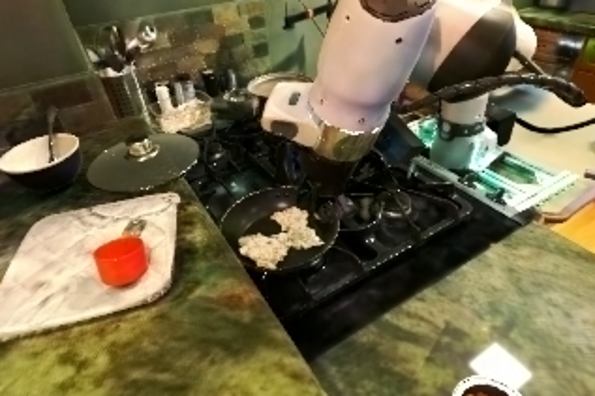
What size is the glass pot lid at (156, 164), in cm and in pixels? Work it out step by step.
True span: about 18.8 cm
Opposite edges: (90, 164), (194, 164)
Span in the image = 194 - 90 = 104 px
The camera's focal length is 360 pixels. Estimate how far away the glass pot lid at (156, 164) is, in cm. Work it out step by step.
Distance = focal length * true span / span in the image = 360 * 18.8 / 104 = 65.1 cm
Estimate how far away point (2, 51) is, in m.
0.641
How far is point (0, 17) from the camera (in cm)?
62.0
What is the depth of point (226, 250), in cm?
46.7
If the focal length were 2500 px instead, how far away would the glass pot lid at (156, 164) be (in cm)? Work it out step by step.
Distance = focal length * true span / span in the image = 2500 * 18.8 / 104 = 451.9 cm
